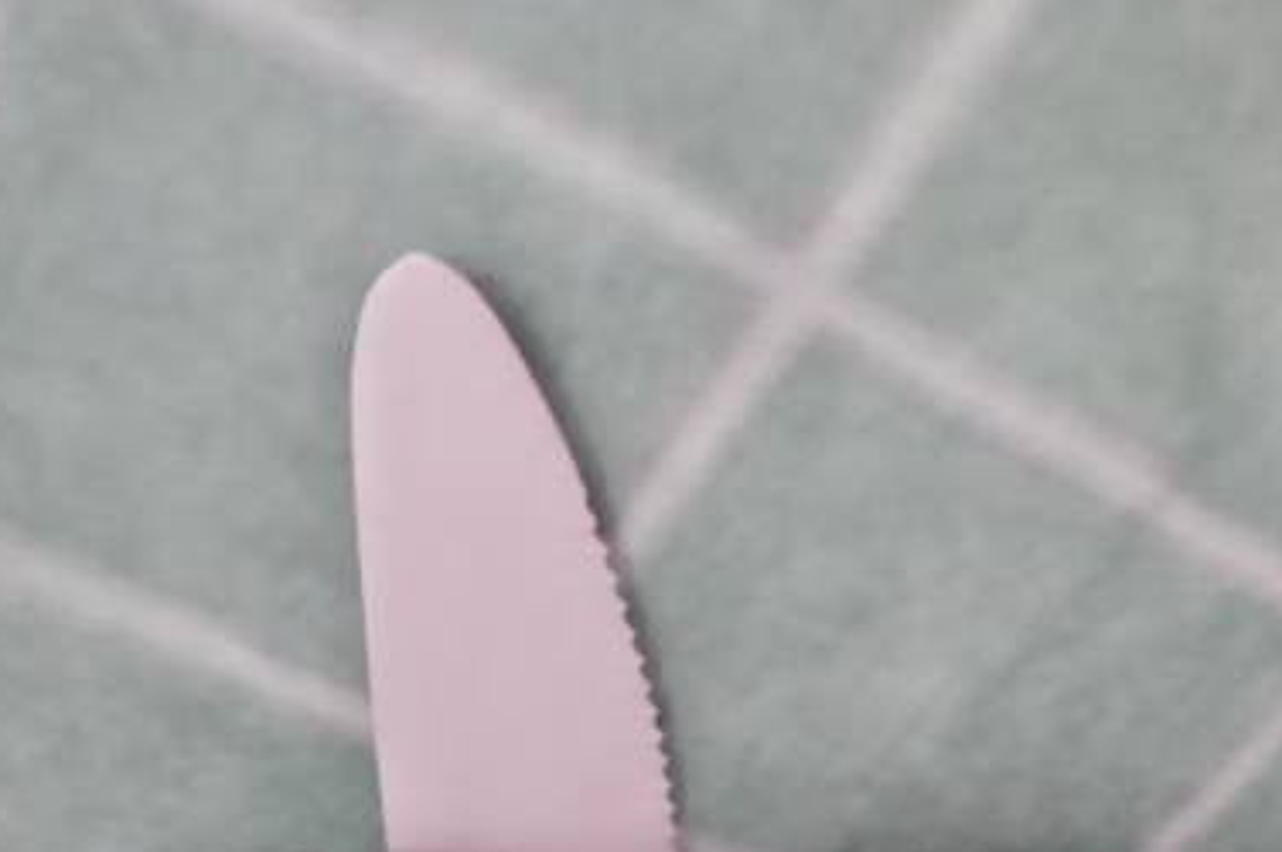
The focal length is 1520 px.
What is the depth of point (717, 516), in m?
0.10
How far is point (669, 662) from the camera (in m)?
0.10
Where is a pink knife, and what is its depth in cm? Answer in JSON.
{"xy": [455, 485], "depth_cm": 9.3}
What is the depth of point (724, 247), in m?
0.09
